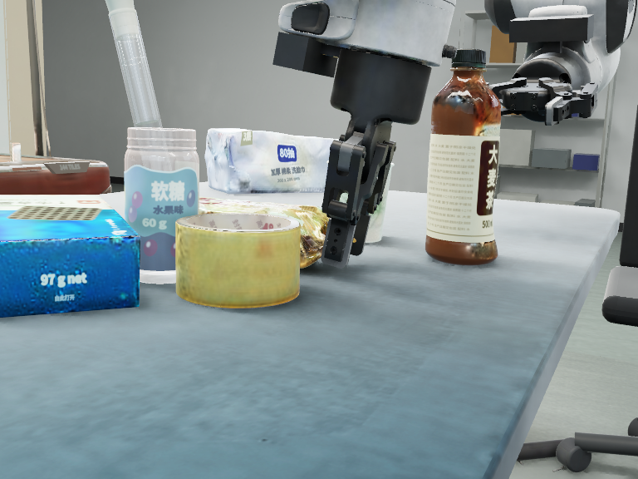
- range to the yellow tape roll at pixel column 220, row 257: 45.9 cm.
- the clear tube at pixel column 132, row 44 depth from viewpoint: 51.2 cm.
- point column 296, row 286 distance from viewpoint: 49.5 cm.
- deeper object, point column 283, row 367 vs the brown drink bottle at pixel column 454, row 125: The brown drink bottle at pixel column 454, row 125.
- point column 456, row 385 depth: 34.6 cm.
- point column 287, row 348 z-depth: 39.1 cm.
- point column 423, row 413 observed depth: 31.1 cm.
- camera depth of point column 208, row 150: 117.7 cm.
